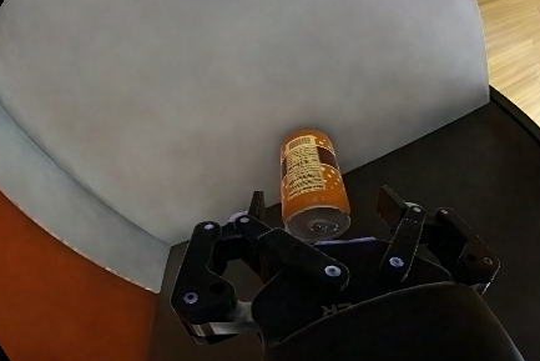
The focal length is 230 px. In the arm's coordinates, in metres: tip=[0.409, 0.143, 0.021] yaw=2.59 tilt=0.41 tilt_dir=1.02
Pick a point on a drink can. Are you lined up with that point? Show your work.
Drink can: pixel (311, 163)
Where the gripper would land: (309, 132)
Error right in the picture ≈ -0.006 m
Error up in the picture ≈ 0.007 m, after correcting for the viewing angle (in raw pixels, the point is below the landing spot)
Picture right, in the arm's axes = (cos(yaw), sin(yaw)) = (cos(2.59), sin(2.59)) = (-0.852, 0.524)
Picture up, in the arm's axes = (-sin(yaw), cos(yaw)) = (-0.524, -0.852)
Move = error right × picture right + error up × picture up = -0.006 × (-0.852, 0.524) + 0.007 × (-0.524, -0.852) = (0.001, -0.009) m
Target = tip + move = (0.409, 0.143) + (0.001, -0.009) = (0.410, 0.134) m
Distance to move = √(0.001² + (-0.009)²) = 0.009 m
Lined up (within 0.02 m)? 0.009 < 0.02, so yes
